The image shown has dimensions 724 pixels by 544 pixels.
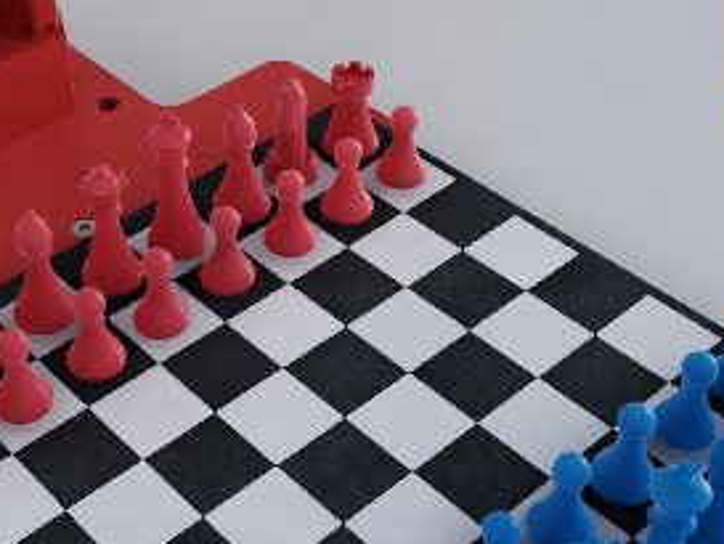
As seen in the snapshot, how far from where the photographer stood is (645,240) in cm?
39.4

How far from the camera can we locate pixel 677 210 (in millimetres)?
404

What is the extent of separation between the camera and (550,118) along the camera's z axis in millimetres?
439

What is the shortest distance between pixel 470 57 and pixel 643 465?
20.7cm

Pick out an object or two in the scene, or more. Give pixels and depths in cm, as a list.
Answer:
- red pawn [27, 407]: 30.4 cm
- red king [173, 141]: 32.9 cm
- red bishop [250, 189]: 36.1 cm

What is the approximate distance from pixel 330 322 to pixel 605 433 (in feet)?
0.236

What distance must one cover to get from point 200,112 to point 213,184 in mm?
46

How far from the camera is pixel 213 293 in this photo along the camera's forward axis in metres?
0.342

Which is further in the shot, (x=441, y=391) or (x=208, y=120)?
(x=208, y=120)

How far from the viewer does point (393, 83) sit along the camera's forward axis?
0.452 metres

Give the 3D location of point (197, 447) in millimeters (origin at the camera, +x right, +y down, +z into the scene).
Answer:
(-38, 40, 305)

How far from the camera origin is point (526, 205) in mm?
404

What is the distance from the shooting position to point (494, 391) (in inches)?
12.67

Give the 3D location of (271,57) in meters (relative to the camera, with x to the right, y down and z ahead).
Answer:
(-0.032, -0.076, 0.464)

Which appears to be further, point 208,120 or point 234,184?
point 208,120

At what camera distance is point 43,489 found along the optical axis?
293 millimetres

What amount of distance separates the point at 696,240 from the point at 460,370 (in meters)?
0.104
